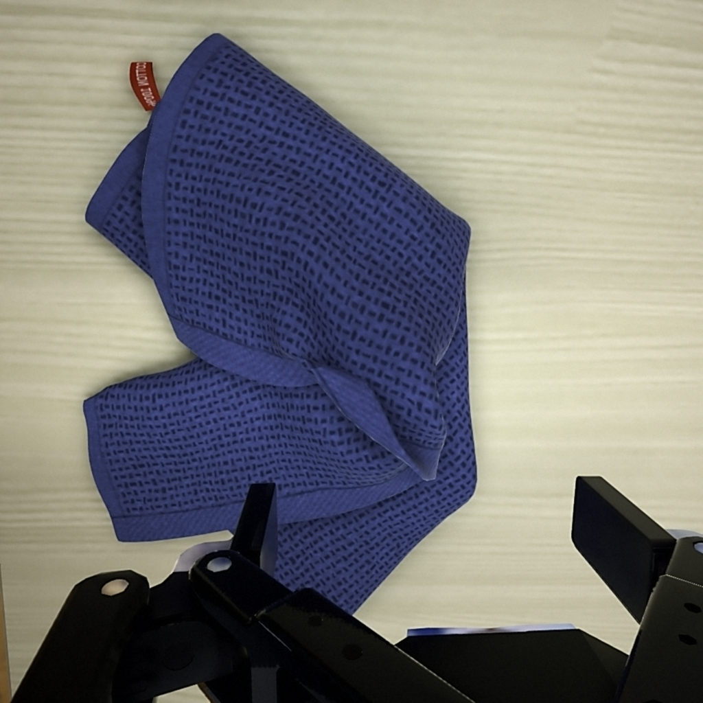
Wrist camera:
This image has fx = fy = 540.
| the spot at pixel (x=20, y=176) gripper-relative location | Left: 16.6 centimetres, up: 10.6 centimetres and forward: 10.5 centimetres |
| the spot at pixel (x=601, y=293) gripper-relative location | Right: 10.8 centimetres, up: 5.2 centimetres and forward: 10.4 centimetres |
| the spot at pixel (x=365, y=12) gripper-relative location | Left: 1.0 centimetres, up: 17.6 centimetres and forward: 10.4 centimetres |
